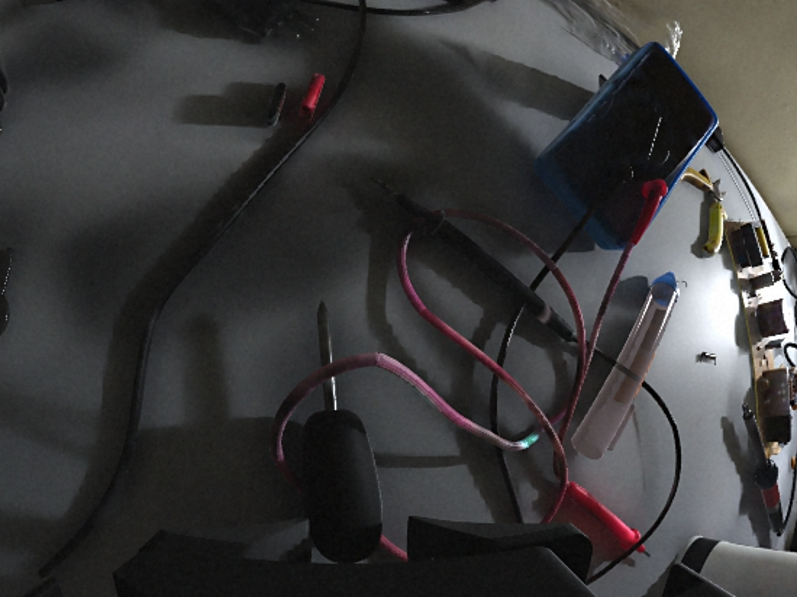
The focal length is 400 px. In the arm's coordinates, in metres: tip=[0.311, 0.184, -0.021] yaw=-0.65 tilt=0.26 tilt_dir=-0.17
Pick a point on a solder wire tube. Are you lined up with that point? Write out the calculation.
Solder wire tube: at (600, 415)
Spot straight below the gripper: (354, 528)
Gap right in the picture ~ 0.115 m
Gap up in the picture ~ 0.035 m
Picture right, in the arm's axes = (cos(yaw), sin(yaw)) = (cos(-0.65), sin(-0.65)) = (0.796, -0.605)
Picture up, in the arm's axes = (-sin(yaw), cos(yaw)) = (0.605, 0.796)
Move = gap right * picture right + gap up * picture up = 0.115 * (0.796, -0.605) + 0.035 * (0.605, 0.796) = (0.113, -0.042) m
Target = tip + move = (0.311, 0.184) + (0.113, -0.042) = (0.424, 0.142) m
Length of the move = sqrt(0.113**2 + (-0.042)**2) = 0.121 m
Lined up (within 0.02 m)? 0.121 >= 0.02, so no
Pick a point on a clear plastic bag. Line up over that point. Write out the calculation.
Clear plastic bag: at (619, 26)
Spot straight below the gripper: (354, 528)
Gap right in the picture ~ 0.246 m
Gap up in the picture ~ 0.350 m
Picture right, in the arm's axes = (cos(yaw), sin(yaw)) = (cos(-0.65), sin(-0.65)) = (0.796, -0.605)
Picture up, in the arm's axes = (-sin(yaw), cos(yaw)) = (0.605, 0.796)
Move = gap right * picture right + gap up * picture up = 0.246 * (0.796, -0.605) + 0.350 * (0.605, 0.796) = (0.408, 0.130) m
Target = tip + move = (0.311, 0.184) + (0.408, 0.130) = (0.719, 0.314) m
Length of the move = sqrt(0.408**2 + 0.130**2) = 0.428 m
Lined up already (within 0.02 m)? 0.428 >= 0.02, so no
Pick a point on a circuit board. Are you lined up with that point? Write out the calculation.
Circuit board: at (786, 389)
Spot straight below the gripper: (354, 528)
Gap right in the picture ~ 0.406 m
Gap up in the picture ~ 0.020 m
Picture right, in the arm's axes = (cos(yaw), sin(yaw)) = (cos(-0.65), sin(-0.65)) = (0.796, -0.605)
Picture up, in the arm's axes = (-sin(yaw), cos(yaw)) = (0.605, 0.796)
Move = gap right * picture right + gap up * picture up = 0.406 * (0.796, -0.605) + 0.020 * (0.605, 0.796) = (0.335, -0.230) m
Target = tip + move = (0.311, 0.184) + (0.335, -0.230) = (0.646, -0.046) m
Length of the move = sqrt(0.335**2 + (-0.230)**2) = 0.406 m
Lined up (within 0.02 m)? 0.406 >= 0.02, so no
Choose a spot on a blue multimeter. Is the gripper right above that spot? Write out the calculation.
Blue multimeter: at (651, 103)
Spot straight below the gripper: (354, 528)
Gap right in the picture ~ 0.155 m
Gap up in the picture ~ 0.192 m
Picture right, in the arm's axes = (cos(yaw), sin(yaw)) = (cos(-0.65), sin(-0.65)) = (0.796, -0.605)
Picture up, in the arm's axes = (-sin(yaw), cos(yaw)) = (0.605, 0.796)
Move = gap right * picture right + gap up * picture up = 0.155 * (0.796, -0.605) + 0.192 * (0.605, 0.796) = (0.240, 0.059) m
Target = tip + move = (0.311, 0.184) + (0.240, 0.059) = (0.551, 0.243) m
Length of the move = sqrt(0.240**2 + 0.059**2) = 0.247 m
Lined up (within 0.02 m)? 0.247 >= 0.02, so no
